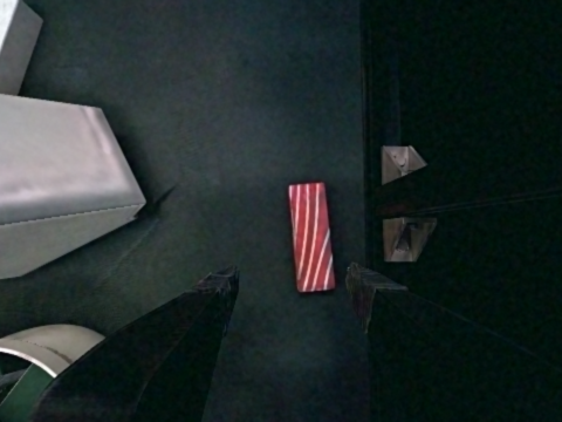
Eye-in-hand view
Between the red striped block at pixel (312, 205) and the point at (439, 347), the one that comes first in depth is the point at (439, 347).
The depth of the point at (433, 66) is 6.0 inches.
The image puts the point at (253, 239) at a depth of 7.5 inches.
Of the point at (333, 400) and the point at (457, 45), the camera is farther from the point at (333, 400).
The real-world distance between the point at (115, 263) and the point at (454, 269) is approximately 8.6 inches.
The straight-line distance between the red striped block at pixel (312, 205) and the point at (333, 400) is 5.5 inches.
